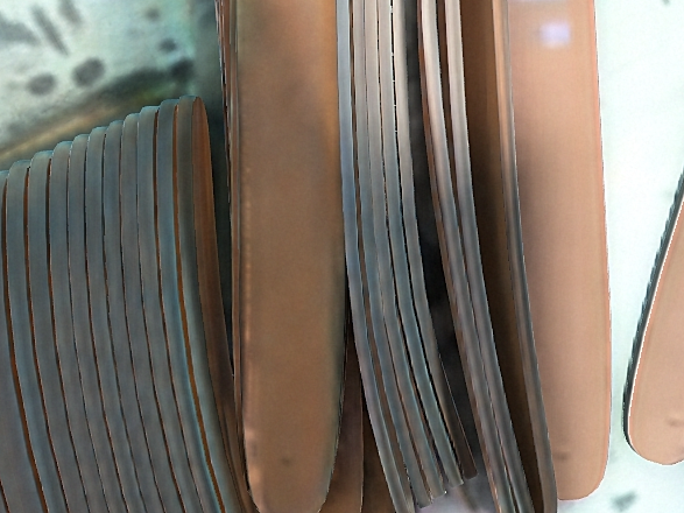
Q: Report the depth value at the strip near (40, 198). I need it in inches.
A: Its depth is about 5.7 inches.
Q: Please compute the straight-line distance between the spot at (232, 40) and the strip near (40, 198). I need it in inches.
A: I'd say 1.8 inches.
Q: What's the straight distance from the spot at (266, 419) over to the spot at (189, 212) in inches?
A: I get 1.6 inches.
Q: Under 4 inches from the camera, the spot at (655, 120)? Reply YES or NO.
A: NO
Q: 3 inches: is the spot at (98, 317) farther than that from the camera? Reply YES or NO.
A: YES
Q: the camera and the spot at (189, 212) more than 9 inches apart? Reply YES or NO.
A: NO
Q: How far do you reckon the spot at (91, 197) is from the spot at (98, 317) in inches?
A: My estimate is 0.9 inches.
